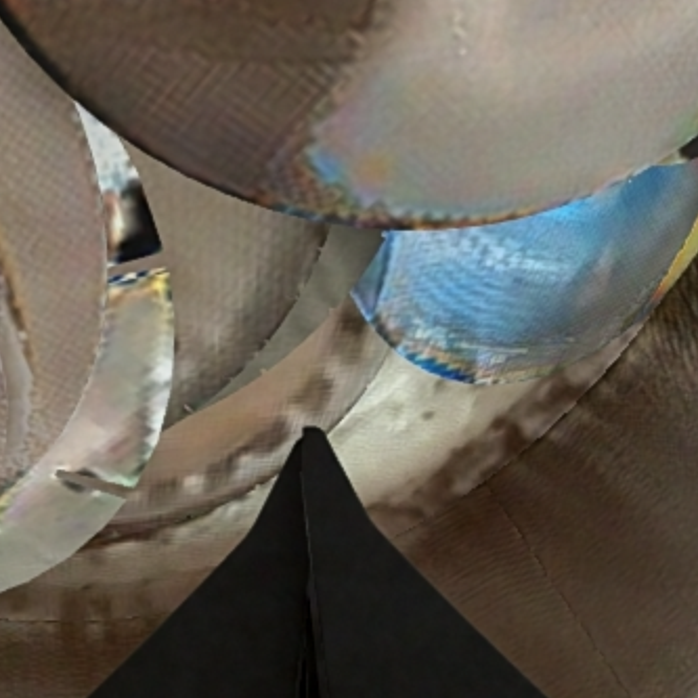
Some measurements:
distance from camera to the point at (219,91)?
=> Roughly 5.7 cm.
So how far away from us is the point at (621,418) in this picture?
=> Roughly 14.7 cm.
In the actual world, the point at (581,644) is how far from the point at (275,411)?
=> Roughly 8.0 cm.
Does the point at (581,644) fall at a range of less than 29 cm from the camera?
=> Yes.
Find the depth of the point at (59,636).
=> Roughly 13.3 cm.
What's the range from the camera to the point at (585,407)?
=> Roughly 15.5 cm.
If I'm looking through this camera, how far away is the point at (275,411)?
=> Roughly 11.4 cm.
How far into the scene is the point at (634,665), counting from the camera?
=> Roughly 11.4 cm.
